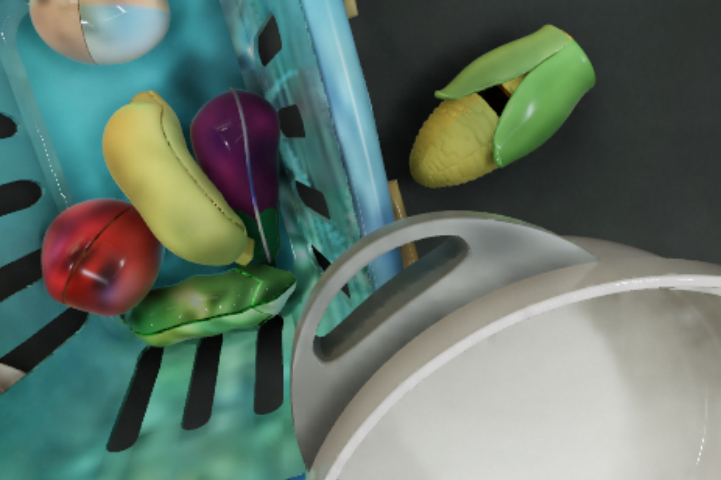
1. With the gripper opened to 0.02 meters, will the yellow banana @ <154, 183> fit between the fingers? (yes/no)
No.
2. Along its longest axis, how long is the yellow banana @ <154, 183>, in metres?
Estimated 0.078 meters.
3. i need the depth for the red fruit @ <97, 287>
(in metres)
Its depth is about 0.261 meters.
